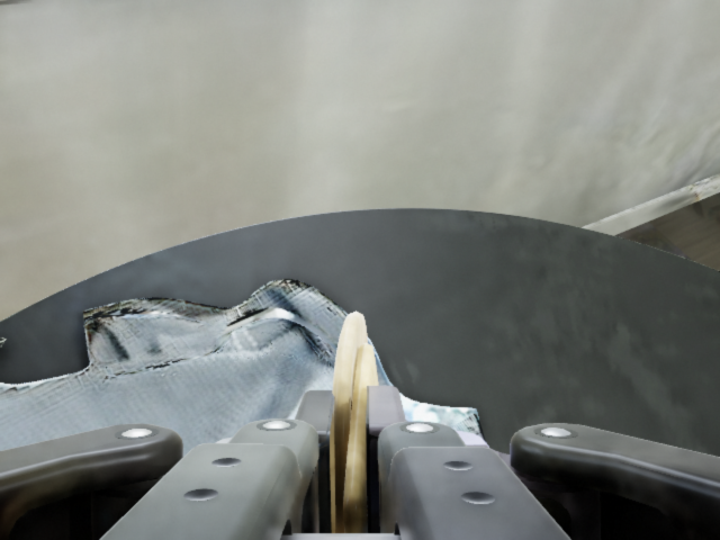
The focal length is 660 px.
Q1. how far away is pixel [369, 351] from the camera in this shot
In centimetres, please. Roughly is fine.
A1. 15 cm or so.

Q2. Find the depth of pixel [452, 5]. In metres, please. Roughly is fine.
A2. Somewhere near 0.91 m.

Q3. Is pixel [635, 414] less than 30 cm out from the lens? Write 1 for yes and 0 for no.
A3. 0

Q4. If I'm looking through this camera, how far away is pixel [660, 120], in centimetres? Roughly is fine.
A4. Maybe 150 cm.

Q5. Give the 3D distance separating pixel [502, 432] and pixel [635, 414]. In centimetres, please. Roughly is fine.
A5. About 11 cm.

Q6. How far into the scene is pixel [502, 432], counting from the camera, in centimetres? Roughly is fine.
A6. Close to 47 cm.

